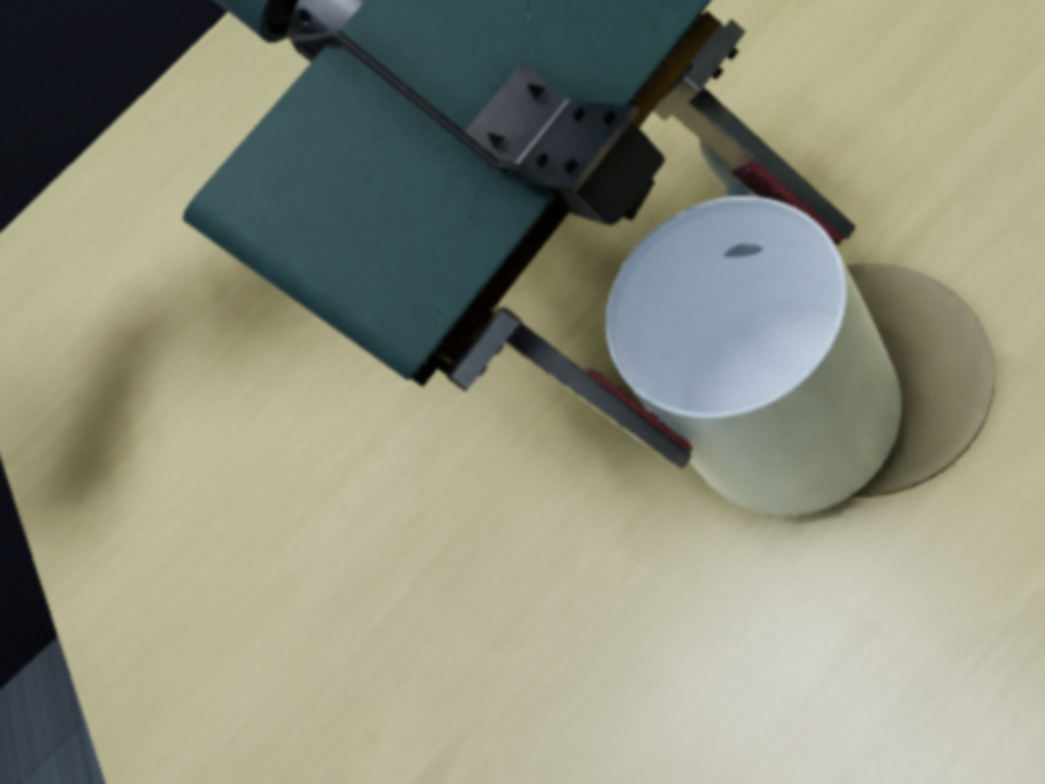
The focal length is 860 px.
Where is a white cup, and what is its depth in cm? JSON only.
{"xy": [732, 334], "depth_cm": 36.0}
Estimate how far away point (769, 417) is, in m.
0.250
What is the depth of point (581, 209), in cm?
23.0
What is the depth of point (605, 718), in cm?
32.4
